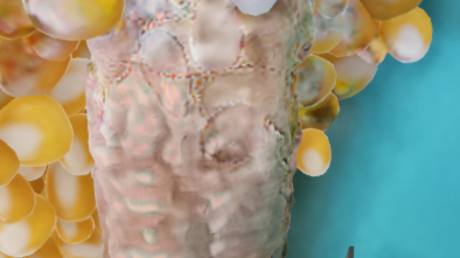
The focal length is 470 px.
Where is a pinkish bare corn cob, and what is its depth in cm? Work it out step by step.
Location: (165, 225)
Edge pixels: (88, 139), (297, 164)
Span in the image = √((297 - 88)² + (164 - 139)²) = 210 px
Physical span ≈ 3.1 cm
Distance from the camera = focal length × physical span / span in the image = 470 × 3.1 / 210 = 6.9 cm
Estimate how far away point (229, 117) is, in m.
0.06
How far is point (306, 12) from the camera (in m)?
0.06
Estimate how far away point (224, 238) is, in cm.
6.6
